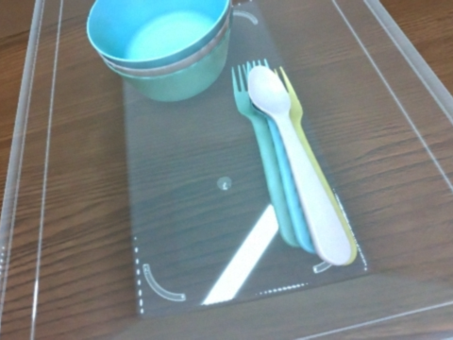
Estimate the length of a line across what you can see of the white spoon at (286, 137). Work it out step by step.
Physical size ≈ 15.9 cm
Opposite edges: (256, 66), (341, 265)
Size in pixels = √((341 − 256)² + (265 − 66)²) = 216 px
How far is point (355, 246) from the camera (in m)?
0.152
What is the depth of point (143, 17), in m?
0.244
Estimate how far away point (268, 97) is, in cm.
20.0
